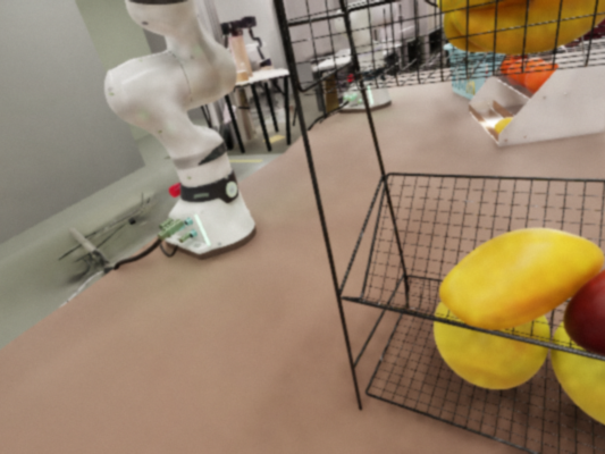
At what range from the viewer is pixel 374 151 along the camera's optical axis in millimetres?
1160

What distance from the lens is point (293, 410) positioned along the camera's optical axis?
1.473ft

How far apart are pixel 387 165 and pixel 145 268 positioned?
685 mm

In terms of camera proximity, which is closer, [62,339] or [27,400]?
[27,400]

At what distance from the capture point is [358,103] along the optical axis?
159.8 cm

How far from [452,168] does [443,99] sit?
0.70 m

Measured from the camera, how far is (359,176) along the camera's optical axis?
40.05 inches

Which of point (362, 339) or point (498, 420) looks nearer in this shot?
point (498, 420)

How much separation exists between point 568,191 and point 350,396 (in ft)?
2.02

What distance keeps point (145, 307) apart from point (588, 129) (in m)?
1.11

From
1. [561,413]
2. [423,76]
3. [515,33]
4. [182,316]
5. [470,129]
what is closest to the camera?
[515,33]

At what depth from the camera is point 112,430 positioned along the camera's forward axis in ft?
1.55

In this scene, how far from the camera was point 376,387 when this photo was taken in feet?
1.43

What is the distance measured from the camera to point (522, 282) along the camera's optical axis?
0.902ft

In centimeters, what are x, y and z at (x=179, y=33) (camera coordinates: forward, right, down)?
(60.1, -20.2, -31.8)

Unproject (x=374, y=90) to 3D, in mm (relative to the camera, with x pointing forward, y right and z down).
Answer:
(1538, 293, -564)

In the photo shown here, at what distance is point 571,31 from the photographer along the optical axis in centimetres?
19.7
